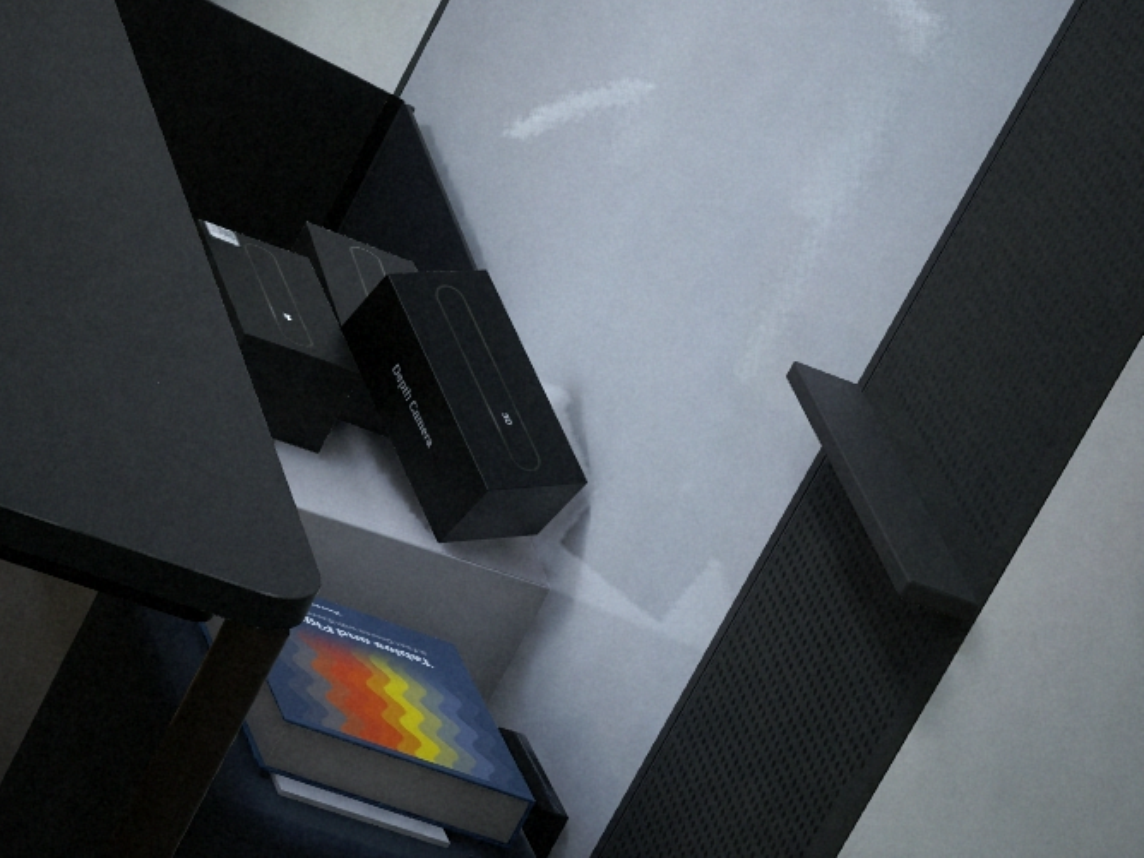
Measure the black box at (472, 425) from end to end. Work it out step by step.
True size ≈ 22.3 cm
Edge pixels: (402, 272), (523, 535)
Size in pixels = √((523 - 402)² + (535 - 272)²) = 289 px
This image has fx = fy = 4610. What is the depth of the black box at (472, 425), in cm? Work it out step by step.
Distance = focal length × true size / size in pixels = 4610 × 22.3 / 289 = 355.7 cm
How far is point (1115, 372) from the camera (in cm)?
283.1
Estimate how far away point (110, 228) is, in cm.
318.2
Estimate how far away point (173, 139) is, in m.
4.221
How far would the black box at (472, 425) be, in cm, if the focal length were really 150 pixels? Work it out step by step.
Distance = focal length × true size / size in pixels = 150 × 22.3 / 289 = 11.6 cm
